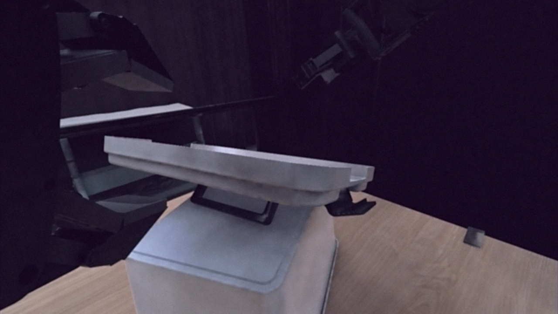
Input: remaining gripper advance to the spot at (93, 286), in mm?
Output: 171 mm.
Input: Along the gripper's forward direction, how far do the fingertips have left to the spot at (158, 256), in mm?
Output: 48 mm.
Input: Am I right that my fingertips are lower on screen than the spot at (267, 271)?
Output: No.
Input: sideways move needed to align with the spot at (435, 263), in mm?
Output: 268 mm to the right.
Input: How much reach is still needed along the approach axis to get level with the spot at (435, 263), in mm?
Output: 212 mm.
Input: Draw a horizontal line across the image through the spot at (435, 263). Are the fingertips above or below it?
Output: Above.
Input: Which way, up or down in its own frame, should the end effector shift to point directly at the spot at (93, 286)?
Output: Down.
